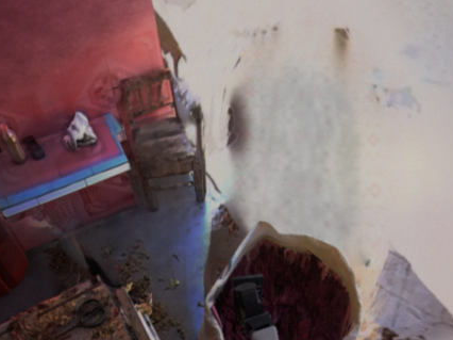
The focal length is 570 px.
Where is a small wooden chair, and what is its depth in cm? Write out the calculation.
Position in the image: (174, 156)
Opposite edges: (140, 80), (174, 189)
Apparent span = √((174 − 140)² + (189 − 80)²) = 114 px
Real span ≈ 55.9 cm
Depth = focal length × real span ÷ apparent span = 570 × 55.9 ÷ 114 = 279.5 cm
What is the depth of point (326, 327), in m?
1.884
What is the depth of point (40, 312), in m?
1.991
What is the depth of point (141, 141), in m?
2.858
